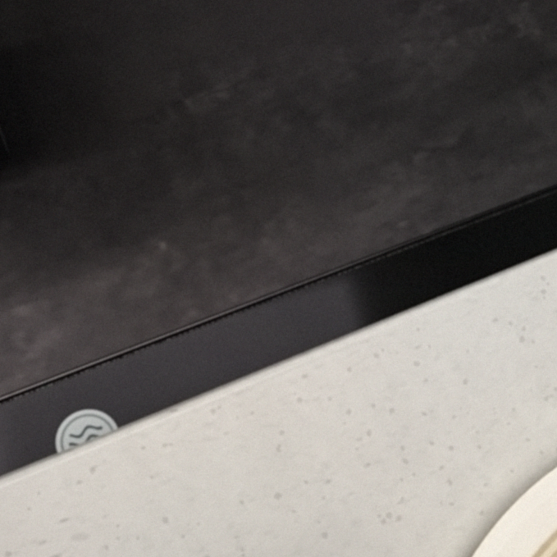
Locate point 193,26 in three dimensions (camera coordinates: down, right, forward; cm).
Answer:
(-29.2, -9.8, 121.3)

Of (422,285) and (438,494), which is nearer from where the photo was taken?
(438,494)

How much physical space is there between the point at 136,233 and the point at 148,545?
3.007 feet

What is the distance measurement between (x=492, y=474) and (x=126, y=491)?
95 mm

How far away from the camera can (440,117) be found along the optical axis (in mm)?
1234

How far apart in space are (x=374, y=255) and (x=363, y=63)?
92.0cm

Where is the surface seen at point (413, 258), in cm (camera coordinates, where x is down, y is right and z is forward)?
(-0.7, 4.6, 35.1)

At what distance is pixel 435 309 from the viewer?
28.3 centimetres

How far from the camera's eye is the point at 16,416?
32.6cm

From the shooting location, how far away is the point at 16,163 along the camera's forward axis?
1.16 meters

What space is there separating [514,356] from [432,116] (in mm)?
981

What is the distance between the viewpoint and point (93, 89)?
1185 millimetres

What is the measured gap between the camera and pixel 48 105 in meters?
1.18

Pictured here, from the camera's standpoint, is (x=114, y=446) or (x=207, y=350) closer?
(x=114, y=446)

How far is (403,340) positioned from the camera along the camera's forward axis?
0.28m

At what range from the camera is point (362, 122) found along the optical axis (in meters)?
1.22

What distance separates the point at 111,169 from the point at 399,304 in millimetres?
865

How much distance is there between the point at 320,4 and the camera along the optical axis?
123.9 centimetres

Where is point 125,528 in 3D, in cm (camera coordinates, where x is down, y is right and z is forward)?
(6.2, -3.8, 26.3)

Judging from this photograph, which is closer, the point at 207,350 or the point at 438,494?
the point at 438,494

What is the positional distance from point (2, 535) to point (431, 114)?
1.04 metres
